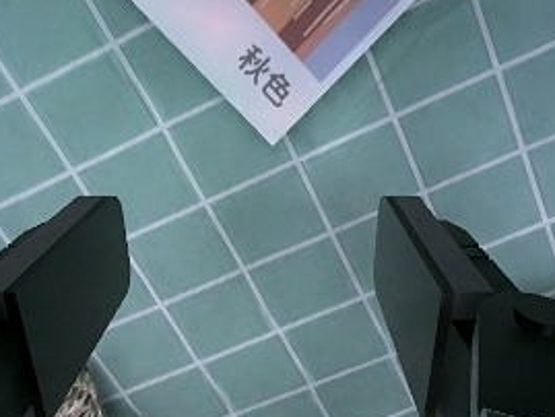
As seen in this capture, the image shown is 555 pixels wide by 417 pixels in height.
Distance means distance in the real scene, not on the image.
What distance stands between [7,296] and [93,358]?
20.8 cm

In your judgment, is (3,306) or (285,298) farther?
(285,298)

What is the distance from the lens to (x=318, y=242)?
219 mm

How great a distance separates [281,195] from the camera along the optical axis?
21.1 centimetres

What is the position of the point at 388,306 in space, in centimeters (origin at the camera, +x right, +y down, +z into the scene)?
(2.1, 1.8, 8.5)

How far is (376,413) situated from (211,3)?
0.728ft

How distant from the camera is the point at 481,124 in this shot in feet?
0.65

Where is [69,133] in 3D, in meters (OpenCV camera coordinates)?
(-0.091, -0.033, 0.202)

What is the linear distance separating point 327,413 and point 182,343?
89 millimetres

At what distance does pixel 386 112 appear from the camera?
0.20 metres

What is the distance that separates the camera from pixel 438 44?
18.7 cm

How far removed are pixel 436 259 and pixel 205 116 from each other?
15.1 centimetres

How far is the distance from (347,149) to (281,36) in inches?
2.19

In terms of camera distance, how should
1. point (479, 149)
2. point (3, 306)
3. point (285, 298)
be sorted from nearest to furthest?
point (3, 306) < point (479, 149) < point (285, 298)

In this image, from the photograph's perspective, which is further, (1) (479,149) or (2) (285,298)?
(2) (285,298)

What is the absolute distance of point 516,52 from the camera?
0.615ft

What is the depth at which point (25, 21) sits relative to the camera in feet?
0.61

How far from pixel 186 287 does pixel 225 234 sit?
35 mm

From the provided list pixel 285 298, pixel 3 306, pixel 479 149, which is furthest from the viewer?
pixel 285 298

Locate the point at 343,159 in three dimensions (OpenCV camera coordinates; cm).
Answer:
(2.9, -2.2, 20.5)

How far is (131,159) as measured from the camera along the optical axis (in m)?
0.21

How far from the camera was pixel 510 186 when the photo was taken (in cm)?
20.8
